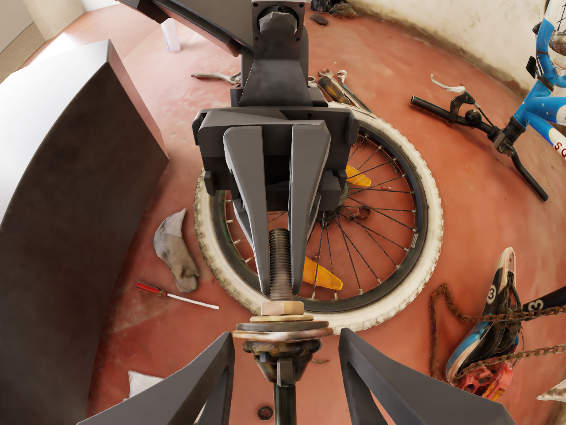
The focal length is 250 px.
(1) Estimate the camera's range to the spot at <177, 110>. Give it in millimetres. Tell me briefly.
Solution: 477 millimeters or so.
(2) So how far away from us is the metal bike component at pixel <279, 326> in this picture in millimetres? Tell me briefly.
Solution: 77 millimeters.
(3) please estimate depth for the rusty bike chain at pixel <522, 313>
Give it in millimetres. Tell me briefly.
Solution: Roughly 181 millimeters.
(4) Work out how far the dirty rag at pixel <166, 249> is from the camera's viewpoint. Give it in millimetres. Tell me briefly.
Solution: I'd say 326 millimeters.
